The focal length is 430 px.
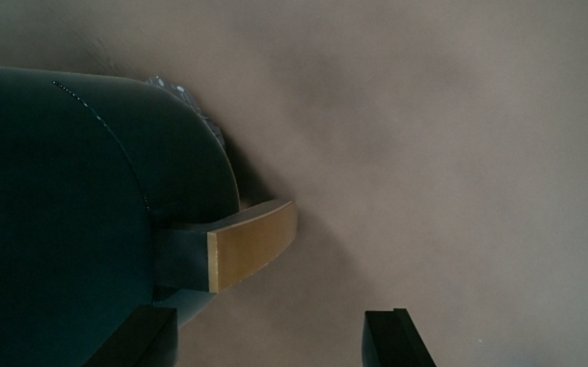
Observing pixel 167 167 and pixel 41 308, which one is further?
pixel 167 167

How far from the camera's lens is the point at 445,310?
13.33 inches

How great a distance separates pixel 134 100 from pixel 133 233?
104 mm

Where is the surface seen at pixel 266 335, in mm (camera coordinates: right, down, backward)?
(-25, 136, -389)

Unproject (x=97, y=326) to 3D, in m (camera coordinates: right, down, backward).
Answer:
(-0.096, 0.070, -0.214)

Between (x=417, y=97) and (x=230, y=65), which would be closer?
(x=417, y=97)

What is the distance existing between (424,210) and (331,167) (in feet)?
0.26

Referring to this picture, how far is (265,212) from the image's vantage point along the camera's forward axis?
0.964 feet

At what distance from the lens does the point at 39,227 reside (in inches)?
7.26

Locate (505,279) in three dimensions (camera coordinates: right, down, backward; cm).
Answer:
(15.8, 7.2, -32.2)

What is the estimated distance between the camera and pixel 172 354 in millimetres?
144

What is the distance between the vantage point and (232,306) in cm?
39.5

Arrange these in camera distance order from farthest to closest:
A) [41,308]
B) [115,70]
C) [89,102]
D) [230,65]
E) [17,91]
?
[115,70] > [230,65] > [89,102] > [17,91] > [41,308]

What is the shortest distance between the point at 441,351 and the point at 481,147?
0.535ft

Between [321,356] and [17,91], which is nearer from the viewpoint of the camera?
[17,91]

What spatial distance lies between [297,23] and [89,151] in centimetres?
19.3

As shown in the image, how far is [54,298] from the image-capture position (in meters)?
0.19

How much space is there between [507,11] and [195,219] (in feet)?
0.84

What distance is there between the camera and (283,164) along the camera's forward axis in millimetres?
362

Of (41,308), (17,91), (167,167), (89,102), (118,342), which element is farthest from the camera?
(167,167)

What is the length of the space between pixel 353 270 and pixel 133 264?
0.605ft

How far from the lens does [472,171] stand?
319mm

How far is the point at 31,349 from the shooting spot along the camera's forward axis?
17.9 centimetres
